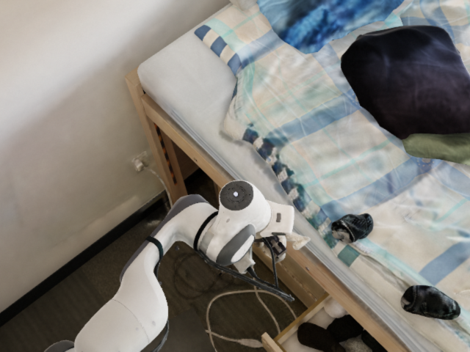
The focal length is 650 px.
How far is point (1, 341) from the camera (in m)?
2.74
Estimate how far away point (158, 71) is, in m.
2.01
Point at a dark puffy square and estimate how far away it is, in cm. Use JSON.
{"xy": [395, 91], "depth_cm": 182.2}
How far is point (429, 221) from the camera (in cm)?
170.0
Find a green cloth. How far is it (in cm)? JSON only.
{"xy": [467, 153], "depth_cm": 174.6}
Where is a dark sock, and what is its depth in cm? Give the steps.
Pixel: (420, 301)
Edge pixels: (403, 295), (460, 309)
Apparent span = √((460 - 403)² + (309 - 295)²) = 59 px
Real span ≈ 13.3 cm
Distance = focal length × real span / apparent span = 650 × 13.3 / 59 = 146.5 cm
